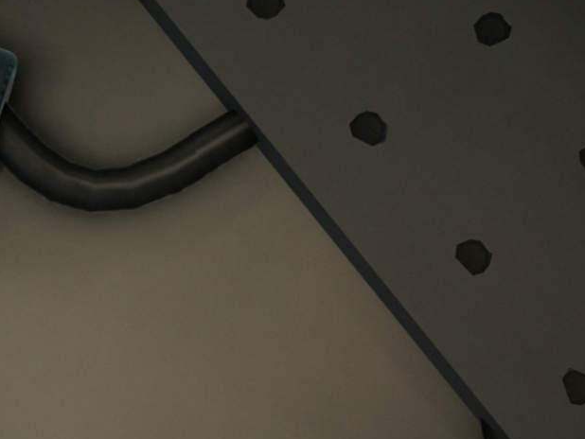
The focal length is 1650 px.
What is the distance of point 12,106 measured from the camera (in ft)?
0.860

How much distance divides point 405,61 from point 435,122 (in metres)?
0.011

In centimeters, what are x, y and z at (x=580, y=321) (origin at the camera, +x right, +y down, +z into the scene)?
(4.4, 1.6, 25.6)

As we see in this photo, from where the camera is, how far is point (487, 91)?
258 millimetres

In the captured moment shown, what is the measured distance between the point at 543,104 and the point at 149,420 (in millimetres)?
79

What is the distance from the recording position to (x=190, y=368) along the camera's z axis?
0.261m

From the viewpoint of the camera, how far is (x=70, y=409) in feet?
0.848

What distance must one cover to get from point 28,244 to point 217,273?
1.19 inches

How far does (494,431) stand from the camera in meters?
0.259

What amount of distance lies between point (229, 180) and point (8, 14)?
0.146ft

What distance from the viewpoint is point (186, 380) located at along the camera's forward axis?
0.261 meters

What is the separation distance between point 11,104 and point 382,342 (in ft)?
0.231

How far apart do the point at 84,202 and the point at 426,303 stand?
54mm

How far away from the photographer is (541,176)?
0.258 metres

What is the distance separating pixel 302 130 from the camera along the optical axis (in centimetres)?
25.4

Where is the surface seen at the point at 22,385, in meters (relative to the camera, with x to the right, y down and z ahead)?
(-0.042, 0.026, 0.258)

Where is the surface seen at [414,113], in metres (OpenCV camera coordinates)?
(0.019, -0.016, 0.256)

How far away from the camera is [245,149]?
26.0 centimetres
